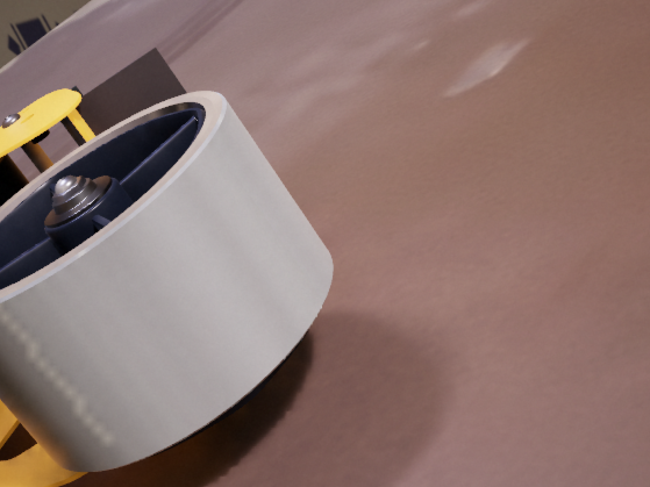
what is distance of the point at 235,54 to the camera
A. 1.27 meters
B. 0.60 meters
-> B
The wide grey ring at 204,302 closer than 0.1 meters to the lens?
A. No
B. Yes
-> A
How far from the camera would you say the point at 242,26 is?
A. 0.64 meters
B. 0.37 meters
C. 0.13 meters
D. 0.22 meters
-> A
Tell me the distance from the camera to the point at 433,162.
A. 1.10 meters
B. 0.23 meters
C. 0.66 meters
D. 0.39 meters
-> D
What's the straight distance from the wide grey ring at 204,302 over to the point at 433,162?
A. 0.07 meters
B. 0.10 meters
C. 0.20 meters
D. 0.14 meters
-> D
